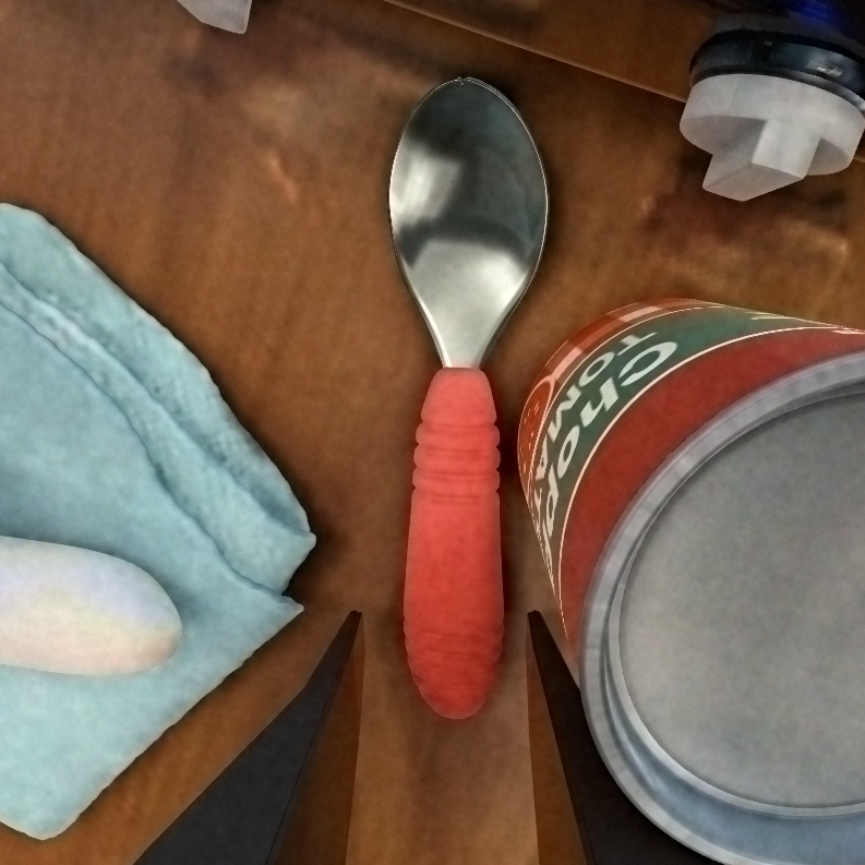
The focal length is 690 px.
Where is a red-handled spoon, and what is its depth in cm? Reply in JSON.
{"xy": [495, 180], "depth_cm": 13.4}
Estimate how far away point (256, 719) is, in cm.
17.4
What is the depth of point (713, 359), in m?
0.083
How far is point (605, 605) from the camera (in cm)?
7.2
